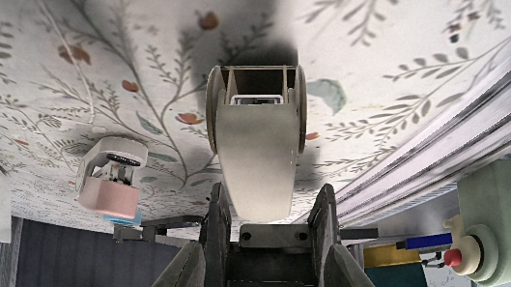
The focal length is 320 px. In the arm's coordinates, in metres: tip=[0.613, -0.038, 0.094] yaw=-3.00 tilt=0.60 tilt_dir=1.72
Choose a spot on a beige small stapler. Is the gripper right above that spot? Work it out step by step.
Beige small stapler: pixel (246, 151)
Spot straight below the gripper: (267, 197)
Error right in the picture ≈ -0.006 m
Error up in the picture ≈ 0.025 m
Picture right, in the arm's axes = (cos(yaw), sin(yaw)) = (cos(-3.00), sin(-3.00)) = (-0.990, -0.141)
Picture up, in the arm's axes = (-sin(yaw), cos(yaw)) = (0.141, -0.990)
Move = error right × picture right + error up × picture up = -0.006 × (-0.990, -0.141) + 0.025 × (0.141, -0.990) = (0.009, -0.024) m
Target = tip + move = (0.613, -0.038) + (0.009, -0.024) = (0.622, -0.062) m
Length of the move = √(0.009² + (-0.024)²) = 0.026 m
Lined up (within 0.02 m)? 0.026 ≥ 0.02, so no
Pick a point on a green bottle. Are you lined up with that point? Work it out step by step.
Green bottle: pixel (486, 244)
Spot straight below the gripper: (267, 197)
Error right in the picture ≈ 0.147 m
Error up in the picture ≈ -0.086 m
Picture right, in the arm's axes = (cos(yaw), sin(yaw)) = (cos(-3.00), sin(-3.00)) = (-0.990, -0.141)
Picture up, in the arm's axes = (-sin(yaw), cos(yaw)) = (0.141, -0.990)
Move = error right × picture right + error up × picture up = 0.147 × (-0.990, -0.141) + (-0.086) × (0.141, -0.990) = (-0.158, 0.064) m
Target = tip + move = (0.613, -0.038) + (-0.158, 0.064) = (0.455, 0.026) m
Length of the move = √((-0.158)² + 0.064²) = 0.170 m
Lined up (within 0.02 m)? 0.170 ≥ 0.02, so no
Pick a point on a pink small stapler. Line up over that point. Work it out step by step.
Pink small stapler: pixel (116, 190)
Spot straight below the gripper: (267, 197)
Error right in the picture ≈ -0.071 m
Error up in the picture ≈ -0.035 m (measured in the arm's xy plane; from this camera angle, the point appears above the landing spot)
Picture right, in the arm's axes = (cos(yaw), sin(yaw)) = (cos(-3.00), sin(-3.00)) = (-0.990, -0.141)
Picture up, in the arm's axes = (-sin(yaw), cos(yaw)) = (0.141, -0.990)
Move = error right × picture right + error up × picture up = -0.071 × (-0.990, -0.141) + (-0.035) × (0.141, -0.990) = (0.065, 0.045) m
Target = tip + move = (0.613, -0.038) + (0.065, 0.045) = (0.678, 0.007) m
Length of the move = √(0.065² + 0.045²) = 0.079 m
Lined up already (within 0.02 m)? 0.079 ≥ 0.02, so no
